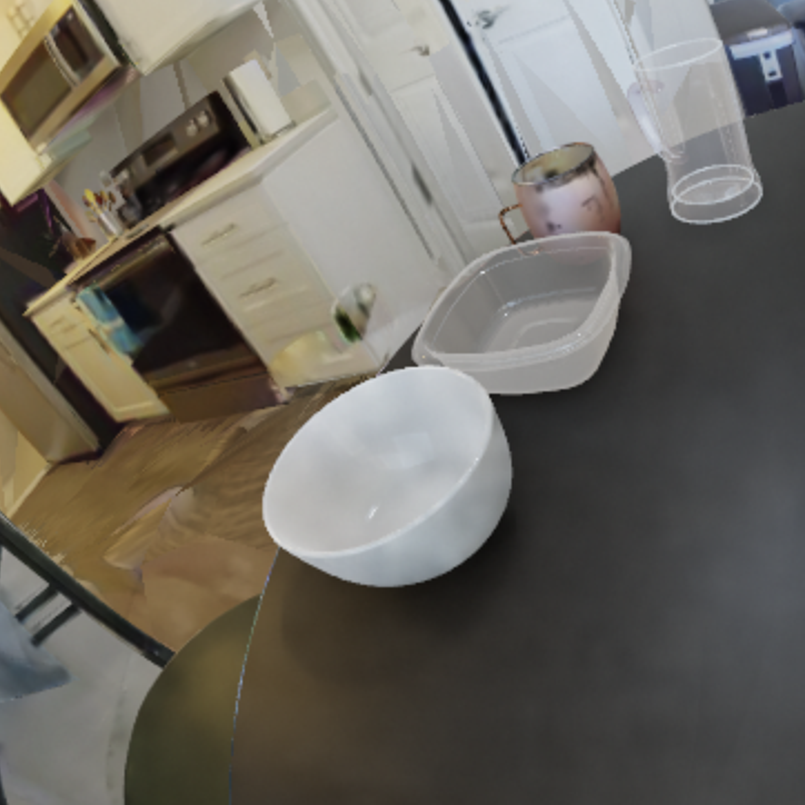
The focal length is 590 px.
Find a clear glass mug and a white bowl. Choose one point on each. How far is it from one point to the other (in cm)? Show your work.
Clear glass mug: pixel (701, 158), depth ≈ 45.9 cm
White bowl: pixel (408, 452), depth ≈ 43.4 cm
Offset across the image ≈ 36.6 cm
Depth offset = 45.9 - 43.4 = 2.5 cm
Total distance = √(offset across the image² + depth offset²) = √(36.6² + 2.5²) = 36.7 cm
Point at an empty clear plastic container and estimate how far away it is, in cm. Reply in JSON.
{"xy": [543, 336], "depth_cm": 49.4}
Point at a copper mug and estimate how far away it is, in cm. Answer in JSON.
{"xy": [581, 196], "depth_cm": 49.9}
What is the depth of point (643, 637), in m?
0.25
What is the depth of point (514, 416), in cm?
43.8
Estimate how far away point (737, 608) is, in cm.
23.5
